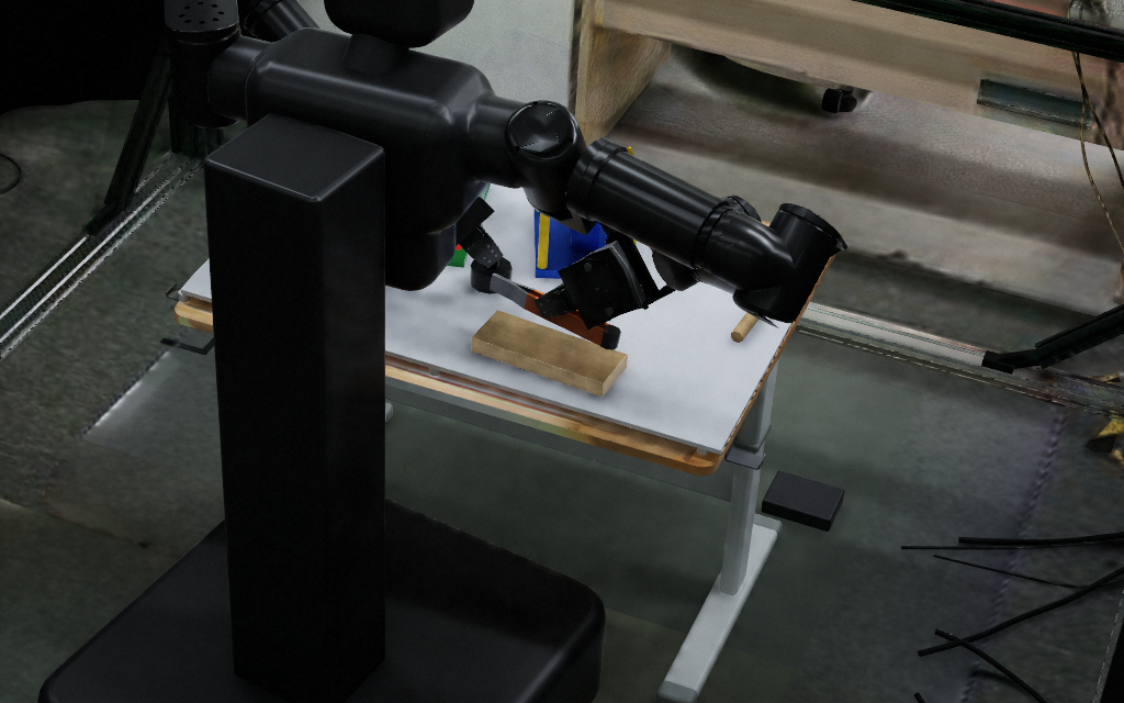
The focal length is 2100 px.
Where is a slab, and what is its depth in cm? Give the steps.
Position in the image: (505, 333)
Edges: (479, 329), (618, 377)
Apparent span = √((618 - 479)² + (377 - 329)²) = 147 px
Actual span ≈ 20.3 cm
Depth = focal length · actual span / apparent span = 2100 · 20.3 / 147 = 290.0 cm
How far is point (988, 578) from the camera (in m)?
3.440
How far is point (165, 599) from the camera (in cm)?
293.0
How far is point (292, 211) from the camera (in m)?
2.312
